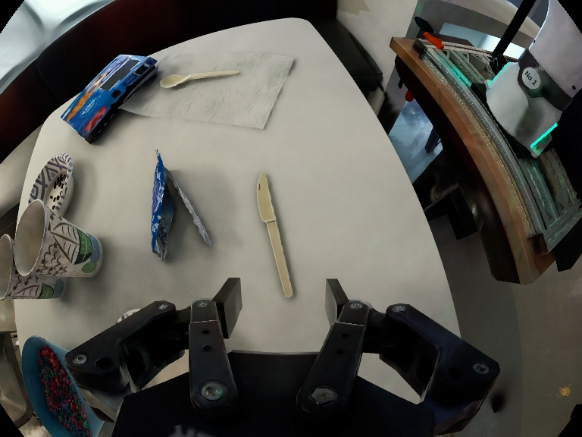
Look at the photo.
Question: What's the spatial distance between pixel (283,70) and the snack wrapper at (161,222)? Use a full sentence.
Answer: The 3D distance between pixel (283,70) and the snack wrapper at (161,222) comes to 30.2 cm.

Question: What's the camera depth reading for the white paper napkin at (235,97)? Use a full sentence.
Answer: As far as I can tell, the white paper napkin at (235,97) is 32.6 cm from the camera.

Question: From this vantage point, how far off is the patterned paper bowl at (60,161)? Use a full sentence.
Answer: The patterned paper bowl at (60,161) has a depth from the camera of 27.7 cm.

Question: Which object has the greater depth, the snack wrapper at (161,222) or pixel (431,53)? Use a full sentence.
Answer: In terms of distance to the camera, between the snack wrapper at (161,222) and pixel (431,53) the larger belongs to pixel (431,53).

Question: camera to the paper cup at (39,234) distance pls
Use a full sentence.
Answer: The distance from the camera to the paper cup at (39,234) is 18.2 cm.

